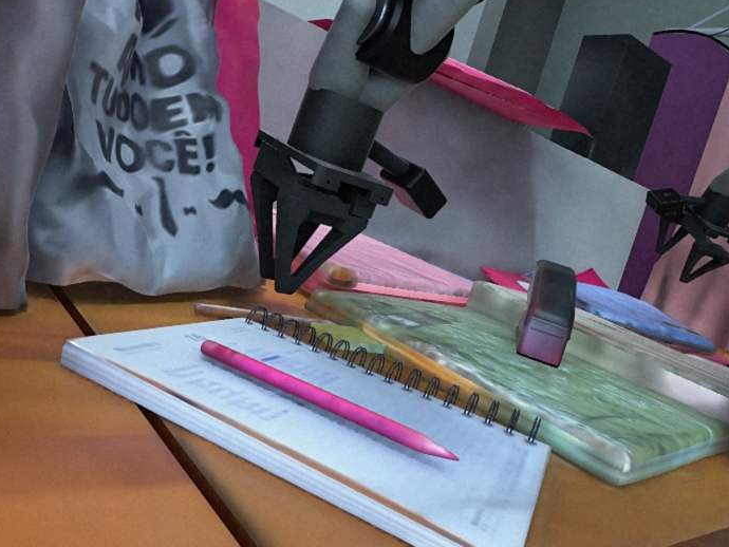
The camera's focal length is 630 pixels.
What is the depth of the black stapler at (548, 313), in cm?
49.9
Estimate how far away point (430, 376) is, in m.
0.447
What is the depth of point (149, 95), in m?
0.482
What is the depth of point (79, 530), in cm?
18.1
